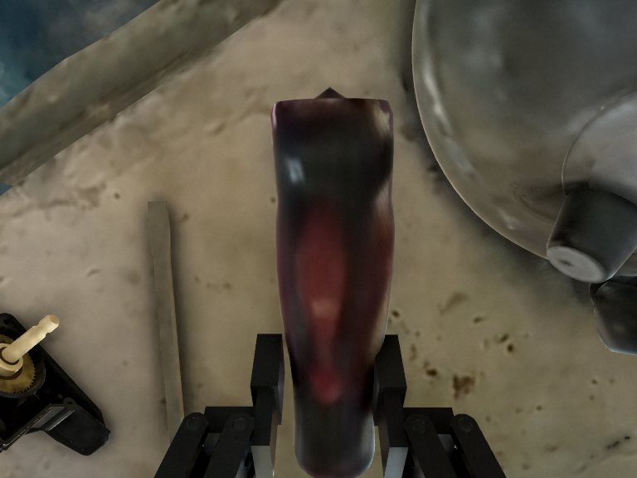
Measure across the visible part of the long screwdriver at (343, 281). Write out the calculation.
Physical span ≈ 3.0 cm
Endpoints: (277, 284), (392, 280)
Apparent span = √((392 − 277)² + (284 − 280)²) = 115 px
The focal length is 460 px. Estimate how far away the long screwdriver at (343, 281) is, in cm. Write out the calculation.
Distance = focal length × physical span ÷ apparent span = 460 × 3.0 ÷ 115 = 12.0 cm
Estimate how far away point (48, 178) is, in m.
0.195
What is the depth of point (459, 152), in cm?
16.4
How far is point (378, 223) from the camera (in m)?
0.109
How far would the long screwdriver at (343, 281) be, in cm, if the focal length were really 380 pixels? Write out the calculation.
Distance = focal length × physical span ÷ apparent span = 380 × 3.0 ÷ 115 = 9.9 cm
